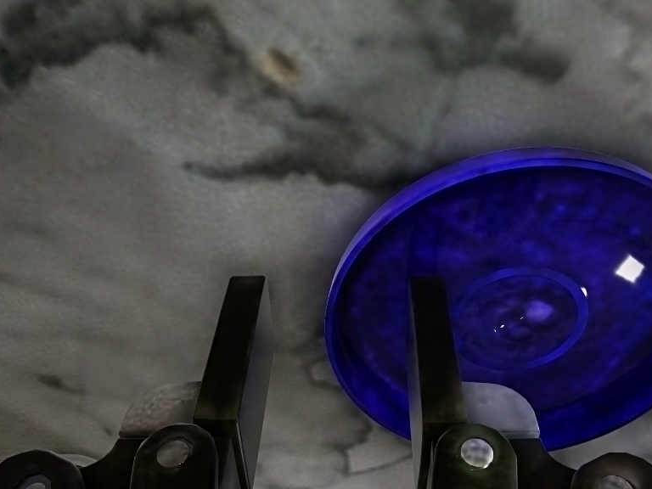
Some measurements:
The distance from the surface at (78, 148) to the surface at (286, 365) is 6.9 cm.
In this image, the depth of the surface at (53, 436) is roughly 18.2 cm.
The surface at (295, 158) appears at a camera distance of 13.0 cm.
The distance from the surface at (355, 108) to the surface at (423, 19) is 2.0 cm.
